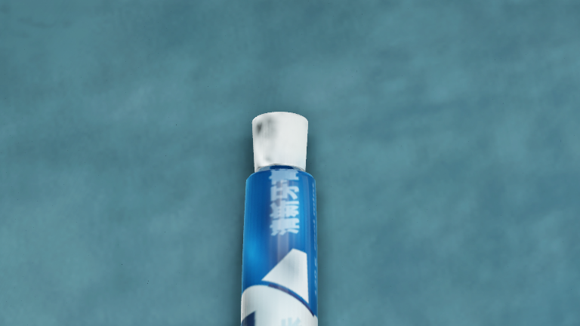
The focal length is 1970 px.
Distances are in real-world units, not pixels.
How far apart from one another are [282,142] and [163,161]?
0.070 metres

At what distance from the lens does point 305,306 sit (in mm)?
968

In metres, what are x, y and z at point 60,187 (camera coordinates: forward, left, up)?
(1.019, 0.119, -0.013)

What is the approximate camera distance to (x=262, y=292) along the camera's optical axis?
38.06 inches

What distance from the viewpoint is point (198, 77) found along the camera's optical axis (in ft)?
3.409

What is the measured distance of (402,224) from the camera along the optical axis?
100.8 cm

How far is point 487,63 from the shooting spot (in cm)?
103.8

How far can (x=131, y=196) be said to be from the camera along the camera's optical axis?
1.017 metres

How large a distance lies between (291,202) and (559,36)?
0.583 ft

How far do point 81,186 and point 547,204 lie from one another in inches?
9.44

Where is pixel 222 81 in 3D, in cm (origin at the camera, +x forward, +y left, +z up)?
(103.8, 3.6, 4.3)

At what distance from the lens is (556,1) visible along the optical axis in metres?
1.049

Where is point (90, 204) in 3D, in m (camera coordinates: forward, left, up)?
(1.016, 0.103, -0.021)

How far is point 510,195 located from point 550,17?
4.04 inches

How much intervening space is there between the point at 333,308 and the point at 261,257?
0.162ft

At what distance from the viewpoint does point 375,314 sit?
0.992 metres

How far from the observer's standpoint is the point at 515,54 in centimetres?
103.9

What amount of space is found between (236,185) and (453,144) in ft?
0.377
